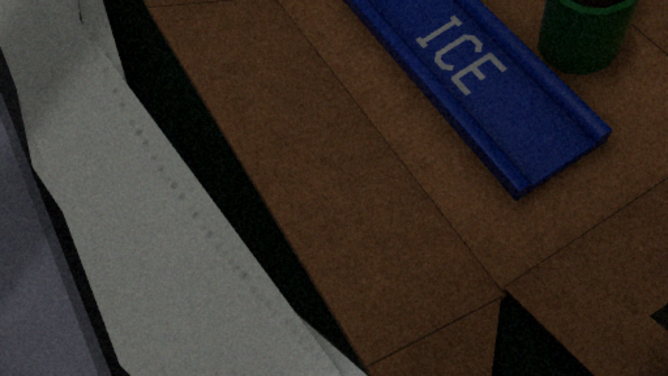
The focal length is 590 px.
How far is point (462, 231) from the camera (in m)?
0.323
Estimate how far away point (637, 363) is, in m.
0.246
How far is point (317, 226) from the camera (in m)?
0.298
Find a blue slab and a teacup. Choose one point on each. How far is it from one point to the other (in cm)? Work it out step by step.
Blue slab: at (506, 107), depth ≈ 33.8 cm
Teacup: at (591, 31), depth ≈ 31.2 cm
Offset across the image ≈ 5.2 cm
Depth offset = 33.8 - 31.2 = 2.6 cm
Total distance = √(offset across the image² + depth offset²) = √(5.2² + 2.6²) = 5.8 cm
